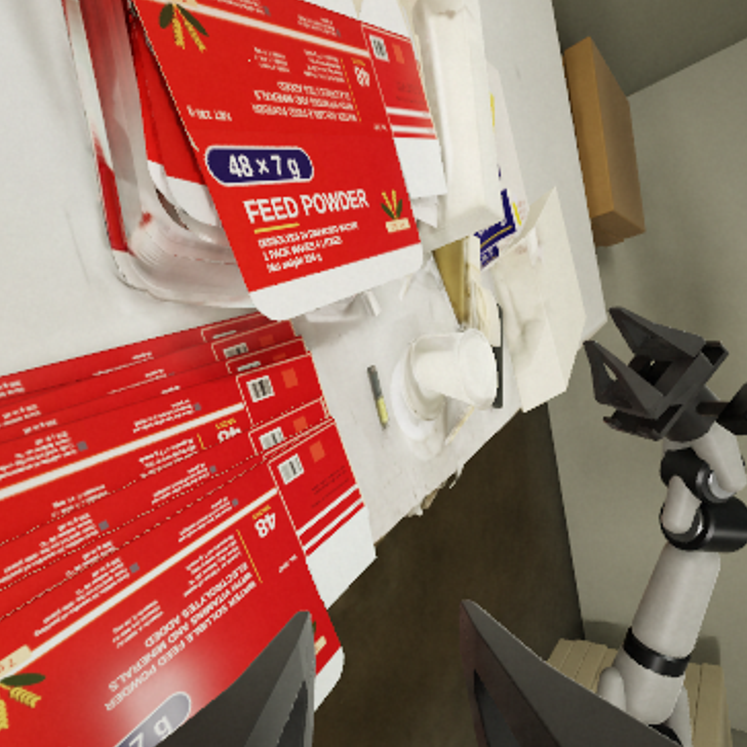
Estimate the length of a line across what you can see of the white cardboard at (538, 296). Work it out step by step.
Real size: about 28.2 cm
Opposite edges: (523, 229), (561, 393)
Size in pixels = sqrt((561 - 523)^2 + (393 - 229)^2) = 168 px
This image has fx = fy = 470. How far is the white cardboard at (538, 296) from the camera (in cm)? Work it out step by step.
Distance from the camera = focal length * real size / size in pixels = 470 * 28.2 / 168 = 78.9 cm
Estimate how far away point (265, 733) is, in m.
0.069
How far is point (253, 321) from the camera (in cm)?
40.3
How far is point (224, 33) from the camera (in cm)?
29.2
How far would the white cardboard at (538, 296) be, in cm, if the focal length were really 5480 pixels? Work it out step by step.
Distance from the camera = focal length * real size / size in pixels = 5480 * 28.2 / 168 = 919.9 cm
